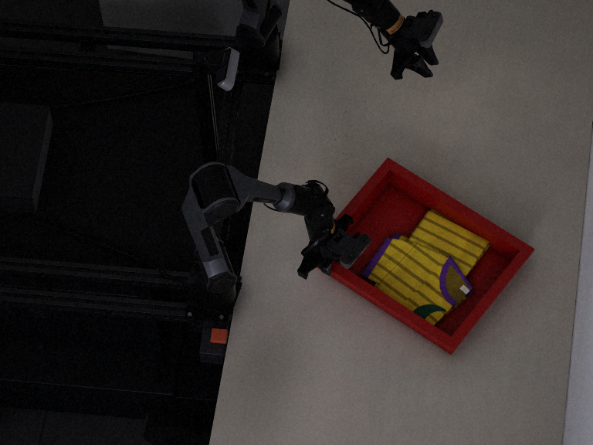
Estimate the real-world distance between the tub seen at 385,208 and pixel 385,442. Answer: That's roughly 0.54 meters.
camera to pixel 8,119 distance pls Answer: The depth is 4.65 meters.
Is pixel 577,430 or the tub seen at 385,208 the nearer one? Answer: The nearer one is pixel 577,430.
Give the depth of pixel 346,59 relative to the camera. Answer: 4.78 meters.
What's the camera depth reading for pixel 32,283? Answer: Roughly 4.77 meters.
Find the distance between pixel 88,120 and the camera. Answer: Somewhere near 4.72 meters.
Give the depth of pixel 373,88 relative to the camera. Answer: It's about 4.74 meters away.
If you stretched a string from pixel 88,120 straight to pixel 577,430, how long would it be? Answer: My estimate is 1.50 meters.
